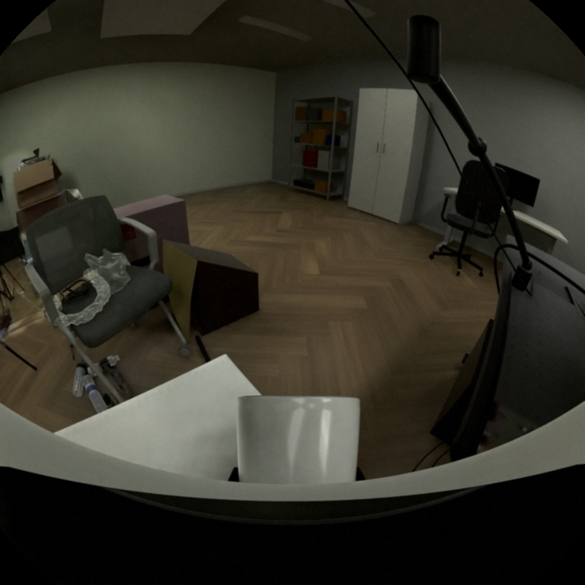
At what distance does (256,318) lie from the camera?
153.0cm

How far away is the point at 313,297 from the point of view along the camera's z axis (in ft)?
5.71

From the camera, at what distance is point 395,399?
107.3 centimetres

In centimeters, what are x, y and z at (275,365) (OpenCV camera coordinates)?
(-8.5, 35.9, 123.3)

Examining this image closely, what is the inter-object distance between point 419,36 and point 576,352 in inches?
21.90

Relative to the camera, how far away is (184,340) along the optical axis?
1.20 m

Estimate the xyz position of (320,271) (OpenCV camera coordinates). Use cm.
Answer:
(22.6, -17.1, 206.3)

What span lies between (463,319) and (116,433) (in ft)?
6.56

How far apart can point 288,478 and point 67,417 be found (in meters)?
1.35

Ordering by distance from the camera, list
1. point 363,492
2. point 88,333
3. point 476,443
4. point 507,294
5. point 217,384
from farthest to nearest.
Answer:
point 88,333 > point 507,294 > point 217,384 > point 476,443 > point 363,492

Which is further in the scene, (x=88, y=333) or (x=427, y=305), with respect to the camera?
(x=427, y=305)

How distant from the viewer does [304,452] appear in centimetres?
11.9

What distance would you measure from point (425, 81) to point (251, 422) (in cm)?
31.1

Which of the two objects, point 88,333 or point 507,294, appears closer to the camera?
point 507,294

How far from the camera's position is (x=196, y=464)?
0.662 feet

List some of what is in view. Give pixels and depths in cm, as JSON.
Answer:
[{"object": "water bottle", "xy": [95, 395], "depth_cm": 88.5}, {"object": "gray chair", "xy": [91, 222], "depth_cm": 93.9}, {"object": "crumpled bag", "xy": [112, 273], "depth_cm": 89.3}, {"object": "translucent curved packaging", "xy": [85, 316], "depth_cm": 71.2}]

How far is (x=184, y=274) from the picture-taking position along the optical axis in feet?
3.80

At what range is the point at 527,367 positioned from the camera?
0.833 ft
